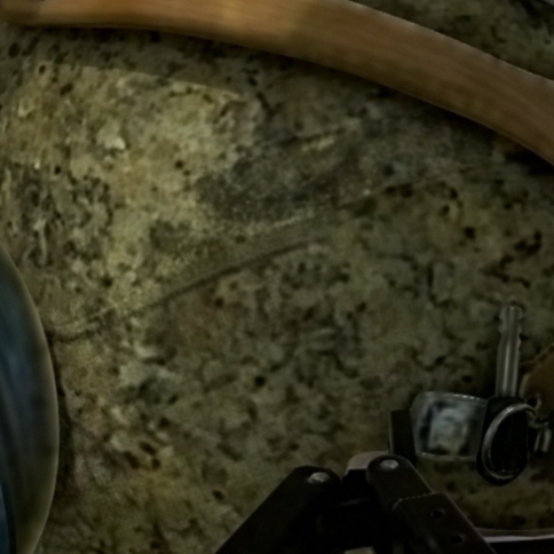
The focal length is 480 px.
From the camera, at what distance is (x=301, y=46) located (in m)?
0.131

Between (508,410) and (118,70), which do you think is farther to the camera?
(118,70)

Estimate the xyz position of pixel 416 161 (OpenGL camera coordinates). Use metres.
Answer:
(0.041, 0.037, -0.144)

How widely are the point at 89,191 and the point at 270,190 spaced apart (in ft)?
0.228

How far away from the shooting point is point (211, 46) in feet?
0.508

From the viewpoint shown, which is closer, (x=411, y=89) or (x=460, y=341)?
(x=411, y=89)

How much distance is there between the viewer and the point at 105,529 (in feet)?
0.641

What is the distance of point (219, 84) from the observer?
0.511 ft

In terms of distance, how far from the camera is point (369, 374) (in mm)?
156

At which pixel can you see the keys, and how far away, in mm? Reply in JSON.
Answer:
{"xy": [501, 437], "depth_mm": 137}

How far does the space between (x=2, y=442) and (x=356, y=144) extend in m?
0.136

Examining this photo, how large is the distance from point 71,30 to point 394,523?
201 millimetres

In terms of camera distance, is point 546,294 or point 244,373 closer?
point 546,294

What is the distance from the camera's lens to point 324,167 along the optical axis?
0.496 ft

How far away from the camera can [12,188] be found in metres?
0.181

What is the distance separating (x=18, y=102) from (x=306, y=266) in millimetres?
139

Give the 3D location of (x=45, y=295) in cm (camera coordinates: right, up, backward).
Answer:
(-9.4, -0.3, -18.3)

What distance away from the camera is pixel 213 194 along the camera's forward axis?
0.161m
